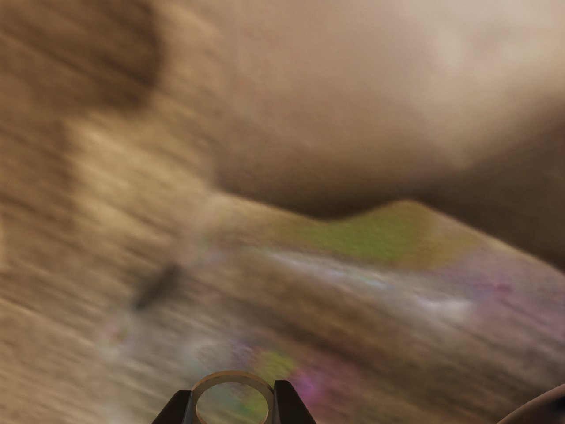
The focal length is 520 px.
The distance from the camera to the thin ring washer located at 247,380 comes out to 0.11 metres.
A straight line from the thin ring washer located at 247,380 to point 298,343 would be 0.03 metres long.
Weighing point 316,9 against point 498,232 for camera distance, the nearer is point 316,9.
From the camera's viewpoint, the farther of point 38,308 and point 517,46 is point 38,308.
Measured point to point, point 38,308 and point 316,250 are 0.07 metres apart.
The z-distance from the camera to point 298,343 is 0.14 metres.
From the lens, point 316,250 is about 0.13 metres away.
